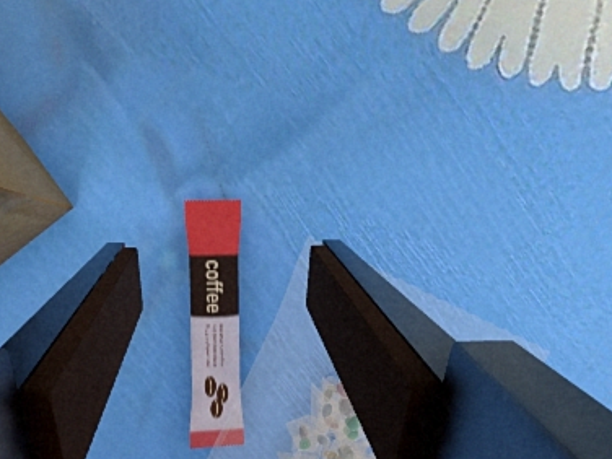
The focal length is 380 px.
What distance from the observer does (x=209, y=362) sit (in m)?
0.138

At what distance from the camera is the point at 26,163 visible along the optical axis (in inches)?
4.46

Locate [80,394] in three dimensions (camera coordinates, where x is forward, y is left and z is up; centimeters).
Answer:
(4.0, 2.9, -2.1)

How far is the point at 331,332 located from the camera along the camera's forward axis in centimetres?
6.8

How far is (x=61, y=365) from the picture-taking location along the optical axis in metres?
0.036

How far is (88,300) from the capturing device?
0.164 feet

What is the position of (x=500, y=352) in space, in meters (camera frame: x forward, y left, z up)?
(0.039, -0.016, -0.012)

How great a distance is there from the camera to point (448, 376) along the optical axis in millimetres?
41

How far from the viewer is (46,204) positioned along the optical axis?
0.110m

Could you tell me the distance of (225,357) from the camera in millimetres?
141

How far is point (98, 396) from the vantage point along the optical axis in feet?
0.151
